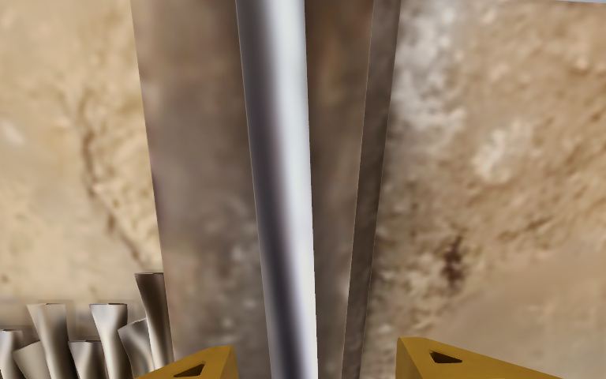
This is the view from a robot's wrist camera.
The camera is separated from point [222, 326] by 11 cm.
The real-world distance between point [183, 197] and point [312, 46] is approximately 4 cm.
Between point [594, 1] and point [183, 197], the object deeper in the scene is point [594, 1].
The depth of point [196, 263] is 10 cm.
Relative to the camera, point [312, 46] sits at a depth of 8 cm.
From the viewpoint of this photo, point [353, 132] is 9 cm away.
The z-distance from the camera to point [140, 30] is 8 cm.
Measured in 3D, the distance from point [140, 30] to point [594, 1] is 16 cm.
